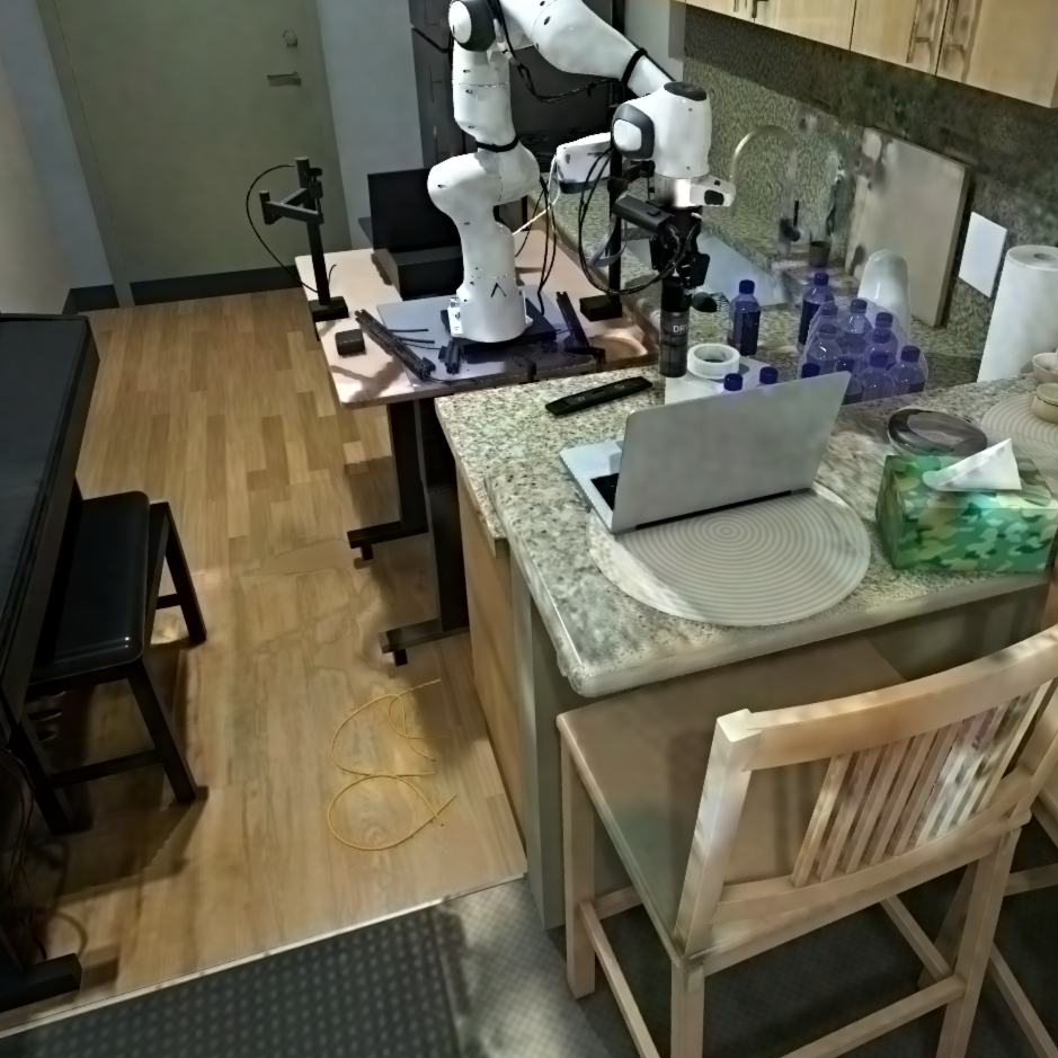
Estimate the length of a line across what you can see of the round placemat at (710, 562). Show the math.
Physical span ≈ 36.0 cm
Edges: (605, 575), (869, 543)
Span in pixels = √((869 − 605)² + (575 − 543)²) = 266 px
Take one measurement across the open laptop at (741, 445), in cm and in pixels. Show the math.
Physical span ≈ 37.1 cm
Edges: (575, 484), (833, 425)
Span in pixels = √((833 − 575)² + (484 − 425)²) = 265 px
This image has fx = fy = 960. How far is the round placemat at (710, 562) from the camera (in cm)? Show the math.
Depth = focal length × physical span / span in pixels = 960 × 36.0 / 266 = 129.9 cm
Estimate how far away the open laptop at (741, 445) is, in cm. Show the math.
Depth = focal length × physical span / span in pixels = 960 × 37.1 / 265 = 134.4 cm
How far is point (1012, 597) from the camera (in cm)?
180.8
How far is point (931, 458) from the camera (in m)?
1.285
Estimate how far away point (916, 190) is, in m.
2.156
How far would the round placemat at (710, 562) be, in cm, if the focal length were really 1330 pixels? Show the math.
Depth = focal length × physical span / span in pixels = 1330 × 36.0 / 266 = 180.0 cm
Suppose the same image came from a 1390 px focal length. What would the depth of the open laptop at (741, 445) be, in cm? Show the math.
Depth = focal length × physical span / span in pixels = 1390 × 37.1 / 265 = 194.6 cm
